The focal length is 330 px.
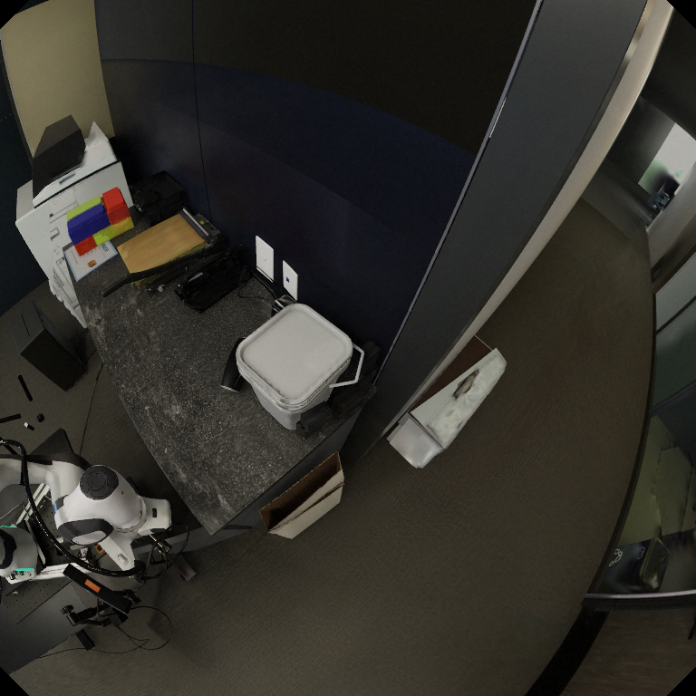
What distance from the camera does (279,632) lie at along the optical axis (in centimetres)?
112.5

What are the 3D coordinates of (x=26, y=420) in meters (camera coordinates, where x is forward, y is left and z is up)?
(1.370, 2.139, -0.480)

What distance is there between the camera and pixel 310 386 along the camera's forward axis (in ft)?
2.160

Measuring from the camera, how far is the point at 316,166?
582 mm

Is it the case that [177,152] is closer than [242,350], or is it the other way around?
[242,350]

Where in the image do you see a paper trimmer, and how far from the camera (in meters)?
(151, 265), 1.004 meters

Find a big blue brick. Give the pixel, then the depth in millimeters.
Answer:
[84, 223], 976 millimeters

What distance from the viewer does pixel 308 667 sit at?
1033mm

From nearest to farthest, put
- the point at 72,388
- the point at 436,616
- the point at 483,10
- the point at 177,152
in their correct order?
1. the point at 483,10
2. the point at 177,152
3. the point at 436,616
4. the point at 72,388

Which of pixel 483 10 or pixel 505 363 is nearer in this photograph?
pixel 483 10

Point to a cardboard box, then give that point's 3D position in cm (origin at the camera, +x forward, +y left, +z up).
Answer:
[324,488], at (100.5, 7.6, -46.6)

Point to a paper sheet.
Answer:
(96, 256)

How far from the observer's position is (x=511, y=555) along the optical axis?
4.747ft

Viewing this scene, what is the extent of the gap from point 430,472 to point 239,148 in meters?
1.727

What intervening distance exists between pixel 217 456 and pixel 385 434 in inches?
45.47

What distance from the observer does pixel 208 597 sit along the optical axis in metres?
1.160

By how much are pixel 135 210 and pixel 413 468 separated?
196.8 centimetres

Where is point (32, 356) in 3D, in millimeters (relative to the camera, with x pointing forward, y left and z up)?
(1183, 1731, -47)

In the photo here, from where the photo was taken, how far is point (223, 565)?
126.5cm

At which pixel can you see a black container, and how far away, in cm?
(149, 193), 113.0 cm

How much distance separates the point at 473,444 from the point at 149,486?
185.6 cm

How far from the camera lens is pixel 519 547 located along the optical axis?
1475mm
